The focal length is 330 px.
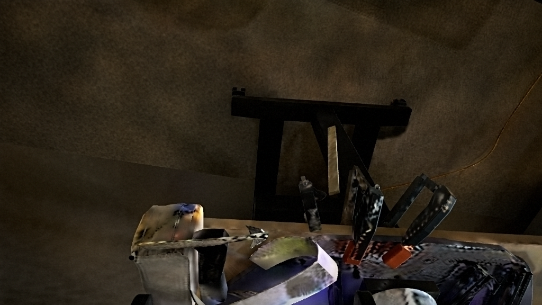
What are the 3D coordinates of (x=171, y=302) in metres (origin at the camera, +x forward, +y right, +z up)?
(0.405, -0.123, -0.184)

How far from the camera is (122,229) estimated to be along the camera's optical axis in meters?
1.42

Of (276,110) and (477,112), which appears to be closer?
(276,110)

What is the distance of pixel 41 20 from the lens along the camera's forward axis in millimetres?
1002

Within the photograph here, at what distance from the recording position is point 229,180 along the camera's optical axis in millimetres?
1321

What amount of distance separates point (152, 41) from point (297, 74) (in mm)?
480

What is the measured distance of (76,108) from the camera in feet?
3.76

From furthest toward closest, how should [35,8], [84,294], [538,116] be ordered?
[84,294]
[538,116]
[35,8]

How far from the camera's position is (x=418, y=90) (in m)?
1.17

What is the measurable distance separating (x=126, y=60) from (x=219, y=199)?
63.2cm

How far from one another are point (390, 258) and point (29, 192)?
140.4cm

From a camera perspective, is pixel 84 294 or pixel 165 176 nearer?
pixel 165 176

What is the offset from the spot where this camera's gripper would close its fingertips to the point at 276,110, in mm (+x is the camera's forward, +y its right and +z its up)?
(907, 23, 197)

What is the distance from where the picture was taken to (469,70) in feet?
3.74

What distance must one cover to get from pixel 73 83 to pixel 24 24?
208 millimetres

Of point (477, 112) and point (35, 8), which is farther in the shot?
point (477, 112)

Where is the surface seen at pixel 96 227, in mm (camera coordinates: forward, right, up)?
(1412, -749, -323)

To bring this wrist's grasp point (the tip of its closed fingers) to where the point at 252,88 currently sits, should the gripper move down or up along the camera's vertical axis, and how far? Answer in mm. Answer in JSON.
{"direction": "up", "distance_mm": 283}

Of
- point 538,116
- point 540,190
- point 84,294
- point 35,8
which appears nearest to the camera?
point 35,8

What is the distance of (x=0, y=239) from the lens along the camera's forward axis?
1.42 metres

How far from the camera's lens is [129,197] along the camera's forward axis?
1.34 m

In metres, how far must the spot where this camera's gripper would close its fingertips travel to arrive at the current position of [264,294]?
0.21

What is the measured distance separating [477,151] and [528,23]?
477mm

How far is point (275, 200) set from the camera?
119.5 centimetres

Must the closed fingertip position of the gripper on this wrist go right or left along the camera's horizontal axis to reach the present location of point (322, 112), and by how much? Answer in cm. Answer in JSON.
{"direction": "right", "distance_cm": 16.8}

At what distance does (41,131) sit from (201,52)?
65.6 centimetres

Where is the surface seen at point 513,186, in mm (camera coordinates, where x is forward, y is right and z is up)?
(1399, 1030, -143)
